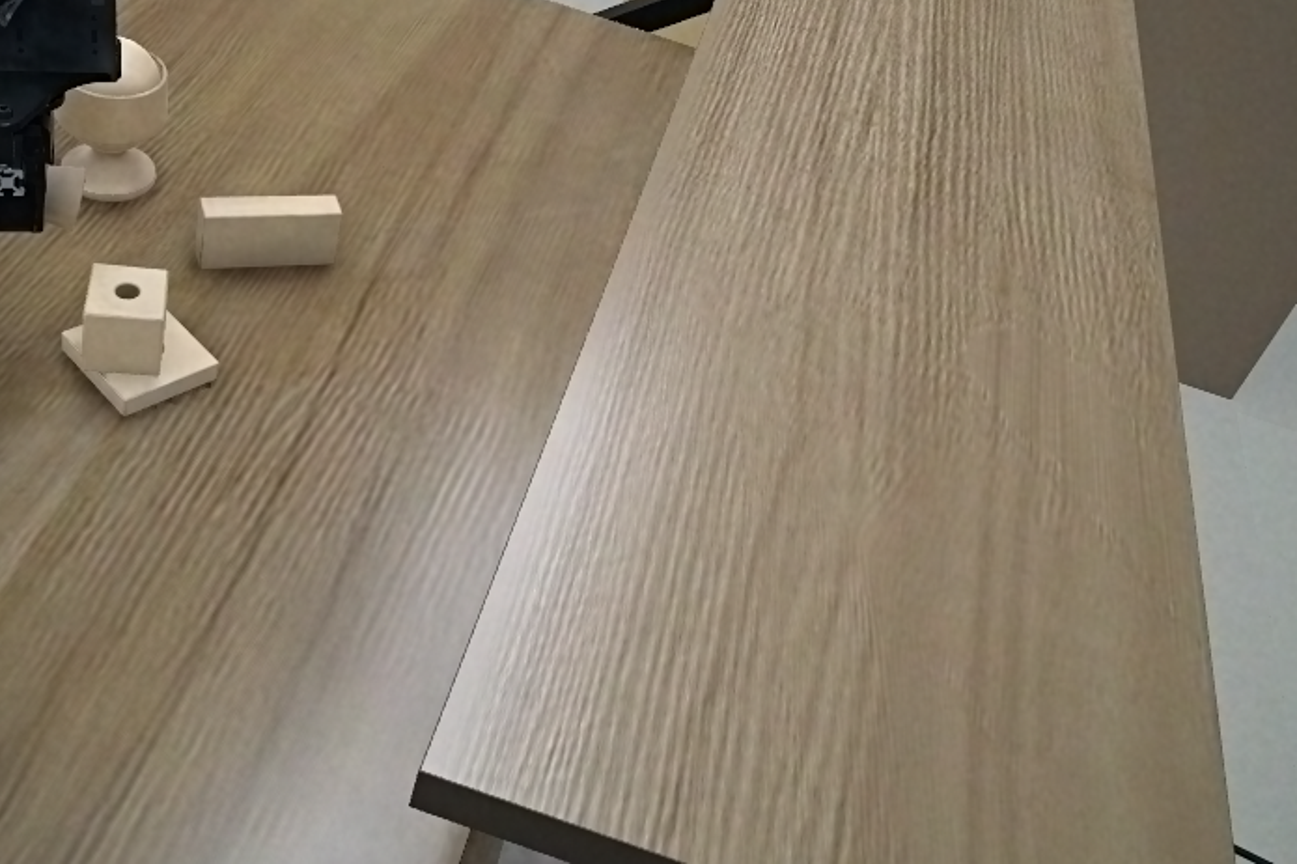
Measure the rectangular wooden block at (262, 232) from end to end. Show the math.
Real size ≈ 6.2 cm
Endpoints: (195, 232), (339, 232)
Apparent size = 339 − 195 = 144 px
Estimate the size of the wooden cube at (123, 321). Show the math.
Real size ≈ 4.2 cm
Endpoints: (120, 372), (128, 266)
Apparent size = √((128 − 120)² + (372 − 266)²) = 106 px
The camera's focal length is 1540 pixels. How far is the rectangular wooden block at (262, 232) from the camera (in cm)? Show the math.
Depth = focal length × real size ÷ apparent size = 1540 × 6.2 ÷ 144 = 66.3 cm
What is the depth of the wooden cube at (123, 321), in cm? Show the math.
Depth = focal length × real size ÷ apparent size = 1540 × 4.2 ÷ 106 = 61.0 cm
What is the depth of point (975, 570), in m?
0.45
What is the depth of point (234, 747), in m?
0.50
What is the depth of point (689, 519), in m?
0.43
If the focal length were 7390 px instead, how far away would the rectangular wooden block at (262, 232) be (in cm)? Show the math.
Depth = focal length × real size ÷ apparent size = 7390 × 6.2 ÷ 144 = 318.2 cm
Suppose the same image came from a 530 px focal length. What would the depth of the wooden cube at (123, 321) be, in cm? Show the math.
Depth = focal length × real size ÷ apparent size = 530 × 4.2 ÷ 106 = 21.0 cm
